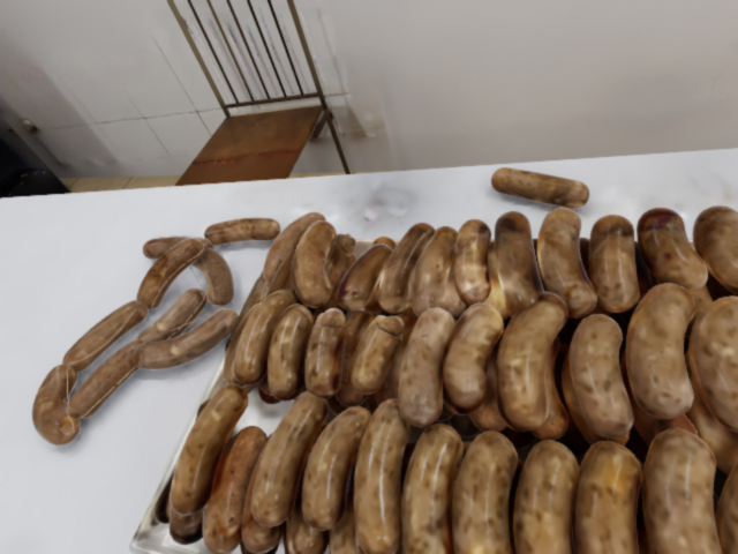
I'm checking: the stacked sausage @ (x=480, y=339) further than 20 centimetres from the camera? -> yes
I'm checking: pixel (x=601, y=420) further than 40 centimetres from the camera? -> no
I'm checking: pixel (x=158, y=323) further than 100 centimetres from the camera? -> no
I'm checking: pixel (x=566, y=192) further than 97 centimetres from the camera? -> no
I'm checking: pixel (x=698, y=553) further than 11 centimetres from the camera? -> yes
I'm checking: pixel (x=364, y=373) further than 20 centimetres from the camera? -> yes
